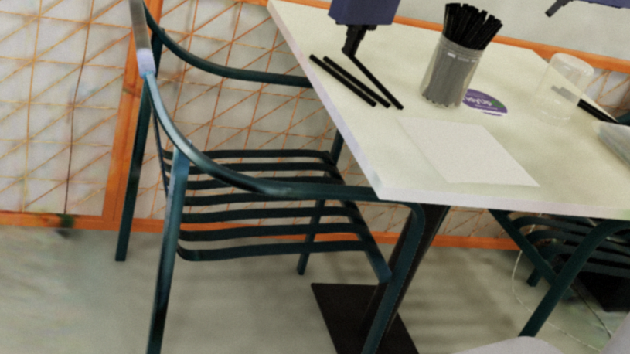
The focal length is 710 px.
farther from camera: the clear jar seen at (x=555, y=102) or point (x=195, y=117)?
Point (x=195, y=117), it's more distant.
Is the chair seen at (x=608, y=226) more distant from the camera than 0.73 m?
yes
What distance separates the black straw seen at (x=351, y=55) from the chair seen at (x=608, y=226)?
Approximately 0.68 m.
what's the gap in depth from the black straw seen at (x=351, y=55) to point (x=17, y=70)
It's 0.23 m deeper.
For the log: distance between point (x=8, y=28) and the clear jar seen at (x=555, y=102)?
My estimate is 1.24 m.
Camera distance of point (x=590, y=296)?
Looks like 2.44 m.
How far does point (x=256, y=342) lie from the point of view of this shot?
About 1.80 m.
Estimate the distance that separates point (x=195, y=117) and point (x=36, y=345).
roughly 0.69 m
